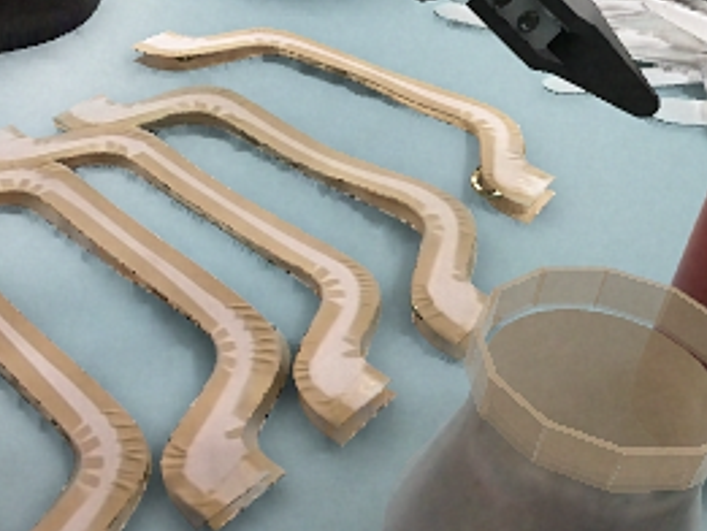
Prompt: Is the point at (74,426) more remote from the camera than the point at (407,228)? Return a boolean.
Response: False

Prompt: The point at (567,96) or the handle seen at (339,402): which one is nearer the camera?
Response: The handle seen at (339,402).

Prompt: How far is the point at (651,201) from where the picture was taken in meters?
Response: Approx. 0.504m.

